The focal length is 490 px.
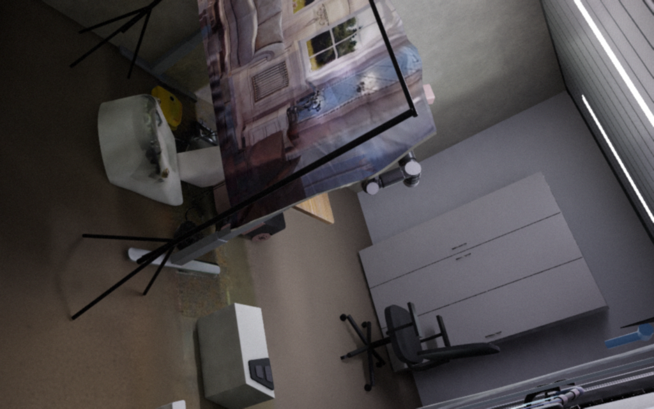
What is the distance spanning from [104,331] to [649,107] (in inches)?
101.81

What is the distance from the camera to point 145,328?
95.10 inches

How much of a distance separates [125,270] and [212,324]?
21.49 inches

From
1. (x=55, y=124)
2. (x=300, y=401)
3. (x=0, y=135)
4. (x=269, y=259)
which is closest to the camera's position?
(x=0, y=135)

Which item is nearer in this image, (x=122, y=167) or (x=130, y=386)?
(x=130, y=386)

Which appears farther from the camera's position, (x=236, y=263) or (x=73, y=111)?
(x=236, y=263)

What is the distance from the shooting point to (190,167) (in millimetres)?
3138

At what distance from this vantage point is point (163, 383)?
2369 millimetres

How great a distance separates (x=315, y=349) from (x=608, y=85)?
2.551 m

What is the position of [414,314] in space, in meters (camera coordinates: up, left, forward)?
(-0.821, -0.658, 3.648)

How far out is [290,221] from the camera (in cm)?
410.9

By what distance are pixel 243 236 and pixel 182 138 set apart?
793 mm

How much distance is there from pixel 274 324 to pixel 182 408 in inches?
45.40

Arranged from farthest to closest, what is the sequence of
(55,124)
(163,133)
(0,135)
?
(163,133), (55,124), (0,135)

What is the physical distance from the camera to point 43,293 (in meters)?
2.054

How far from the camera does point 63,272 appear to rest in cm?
217.3

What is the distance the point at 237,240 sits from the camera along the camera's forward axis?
336.7 cm

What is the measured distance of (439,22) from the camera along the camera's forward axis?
358.3 centimetres

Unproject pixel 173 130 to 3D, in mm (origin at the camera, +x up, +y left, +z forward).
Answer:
(495, 1030, 3265)

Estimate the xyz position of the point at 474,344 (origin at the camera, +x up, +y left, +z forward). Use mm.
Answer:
(-981, -1035, 3407)

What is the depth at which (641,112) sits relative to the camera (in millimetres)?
2237

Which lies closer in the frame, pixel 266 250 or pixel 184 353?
pixel 184 353

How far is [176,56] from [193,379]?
204.4 cm
